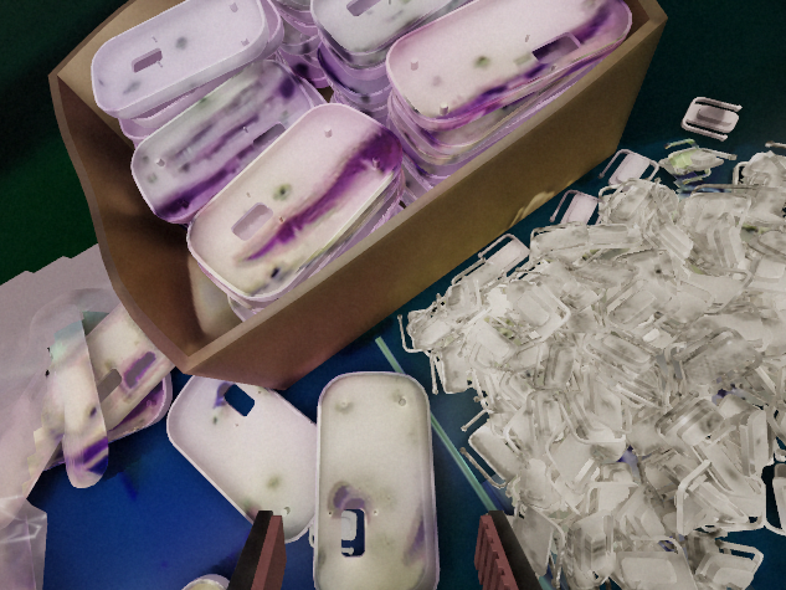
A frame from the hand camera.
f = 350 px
Q1. Where along the depth axis is the plastic shell at (311,203), counting from the camera (mm)? Just the number.
A1. 138

Q2. What is the maximum extent of the plastic shell at (311,203) (mm)? Just the number.
A2. 89

Q3. How much distance lies between the plastic shell at (311,203) and the loose plastic shell at (385,473), point to point (mm)? Just the number.
A3. 115

